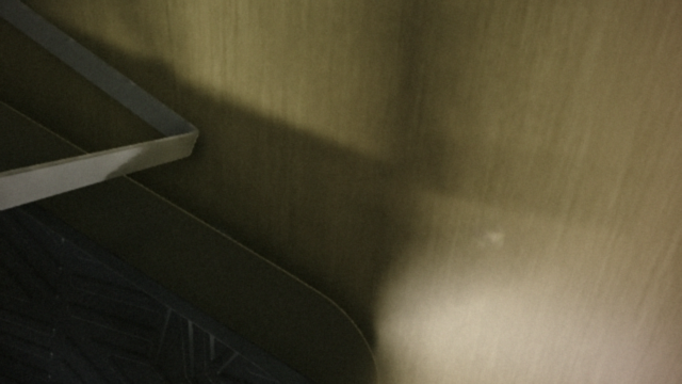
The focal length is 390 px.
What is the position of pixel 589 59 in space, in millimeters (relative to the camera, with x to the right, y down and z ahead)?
(77, -41, 120)

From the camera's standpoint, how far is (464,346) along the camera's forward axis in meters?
0.163

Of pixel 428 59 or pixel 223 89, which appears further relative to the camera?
pixel 223 89

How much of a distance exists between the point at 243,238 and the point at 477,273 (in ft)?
0.346

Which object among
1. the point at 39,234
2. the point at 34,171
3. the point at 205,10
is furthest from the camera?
the point at 39,234

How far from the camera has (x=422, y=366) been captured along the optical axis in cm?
17.2

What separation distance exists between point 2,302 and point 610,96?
0.355 metres

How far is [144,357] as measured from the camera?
22.2 centimetres

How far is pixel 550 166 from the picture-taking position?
0.132m

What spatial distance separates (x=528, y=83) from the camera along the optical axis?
127 millimetres

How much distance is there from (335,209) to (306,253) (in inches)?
1.05

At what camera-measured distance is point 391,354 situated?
6.92 inches

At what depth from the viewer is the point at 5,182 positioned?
10.1 cm

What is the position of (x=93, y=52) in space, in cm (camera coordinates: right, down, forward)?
(-11.5, -6.5, 17.9)

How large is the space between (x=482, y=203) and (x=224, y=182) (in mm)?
112

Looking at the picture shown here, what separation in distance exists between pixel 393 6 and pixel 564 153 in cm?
7.6

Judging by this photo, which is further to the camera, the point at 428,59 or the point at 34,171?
the point at 428,59

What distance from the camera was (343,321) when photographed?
0.154 meters

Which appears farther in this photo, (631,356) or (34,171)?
(631,356)

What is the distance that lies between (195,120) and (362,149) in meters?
0.078

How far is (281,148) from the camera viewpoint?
0.163m

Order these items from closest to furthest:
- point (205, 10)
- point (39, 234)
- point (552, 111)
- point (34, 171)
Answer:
point (34, 171) → point (552, 111) → point (205, 10) → point (39, 234)

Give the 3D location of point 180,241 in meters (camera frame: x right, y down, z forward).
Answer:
(-0.063, 0.019, 0.152)
